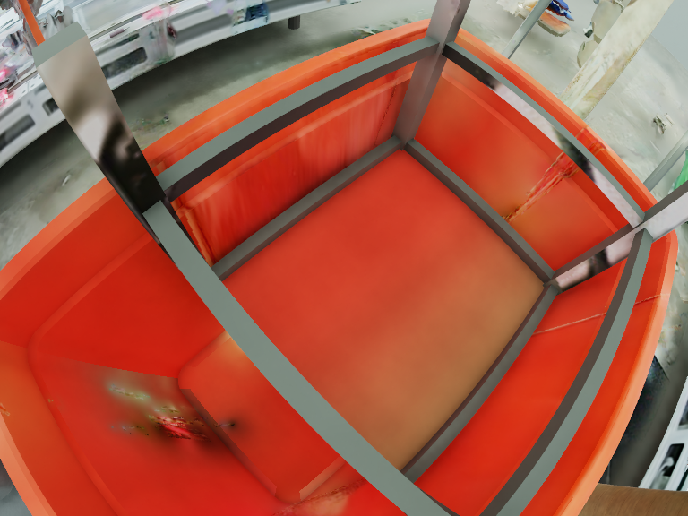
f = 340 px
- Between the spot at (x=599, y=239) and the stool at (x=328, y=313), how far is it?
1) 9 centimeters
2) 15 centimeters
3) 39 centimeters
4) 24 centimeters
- 3) 39 centimeters
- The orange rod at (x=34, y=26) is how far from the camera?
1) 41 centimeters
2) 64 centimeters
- 1) 41 centimeters
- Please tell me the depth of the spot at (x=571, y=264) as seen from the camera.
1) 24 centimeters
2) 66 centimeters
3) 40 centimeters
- 3) 40 centimeters
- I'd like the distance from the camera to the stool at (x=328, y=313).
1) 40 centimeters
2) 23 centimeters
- 1) 40 centimeters
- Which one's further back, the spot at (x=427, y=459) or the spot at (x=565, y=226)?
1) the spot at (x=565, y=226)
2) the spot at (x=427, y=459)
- 1) the spot at (x=565, y=226)
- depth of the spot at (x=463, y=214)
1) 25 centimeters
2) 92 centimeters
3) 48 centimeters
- 3) 48 centimeters
